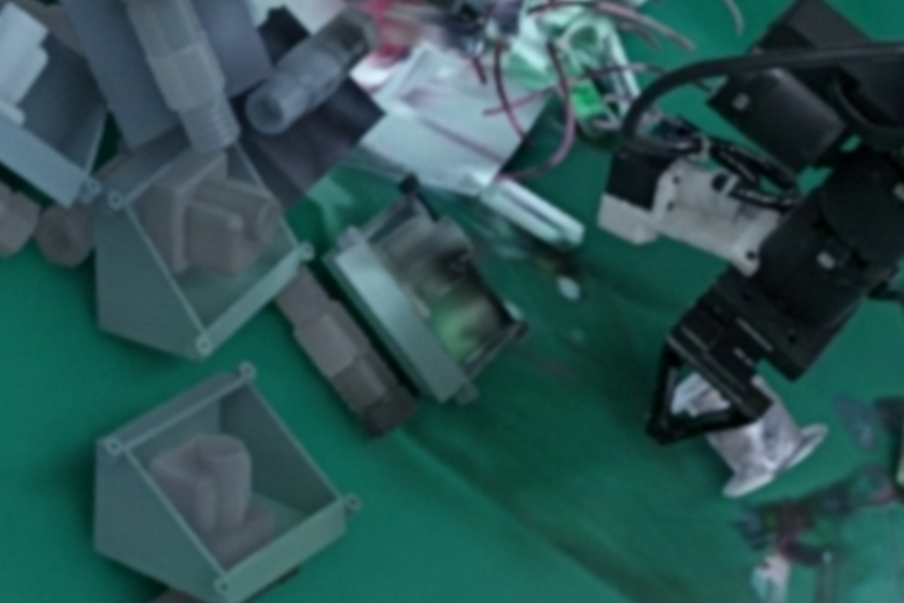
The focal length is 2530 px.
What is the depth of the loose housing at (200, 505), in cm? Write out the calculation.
True span ≈ 9.8 cm
Edge pixels: (117, 559), (298, 442)
Apparent span = √((298 − 117)² + (559 − 442)²) = 216 px
Depth = focal length × true span / apparent span = 2530 × 9.8 / 216 = 114.8 cm
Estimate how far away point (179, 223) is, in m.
1.152
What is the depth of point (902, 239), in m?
1.225
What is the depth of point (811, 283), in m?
1.258
